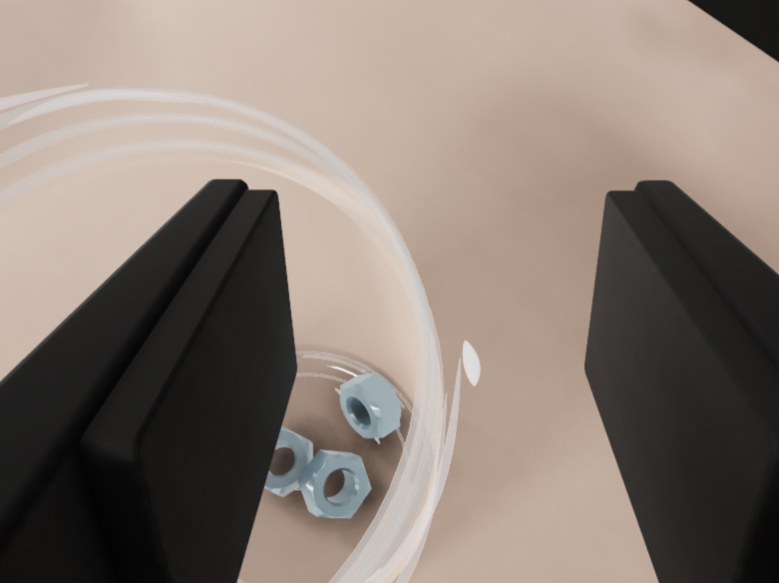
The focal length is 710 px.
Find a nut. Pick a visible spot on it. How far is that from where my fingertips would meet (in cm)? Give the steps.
Where the fingertips would meet: at (441, 285), depth: about 7.8 cm
Nut: at (360, 406), depth: about 21.6 cm
Forward = object depth - fingertip depth = 21.6 - 7.8 = 13.8 cm
Right of the fingertips: about -2.6 cm
Down from the fingertips: about 3.1 cm
Distance = sqrt(forward^2 + right^2 + down^2) = sqrt(13.8^2 + (-2.6)^2 + 3.1^2) = 14.4 cm
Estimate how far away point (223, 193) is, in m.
0.068
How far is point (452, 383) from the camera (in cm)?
22.8
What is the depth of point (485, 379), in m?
0.229
